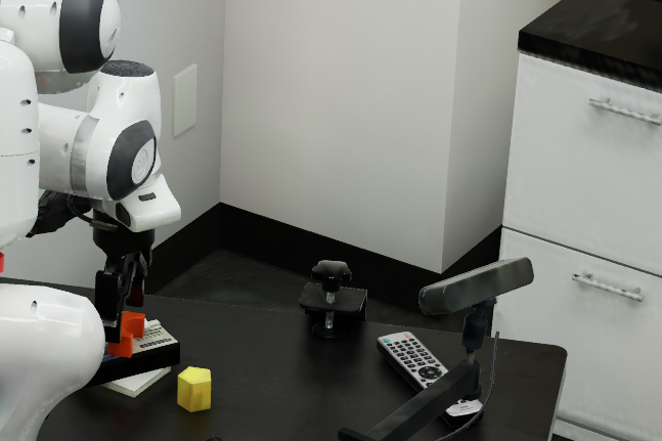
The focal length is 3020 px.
open gripper how much for the yellow block at x=194, y=395? around 0.04 meters
the depth at the yellow block at x=194, y=395? around 3.60 meters
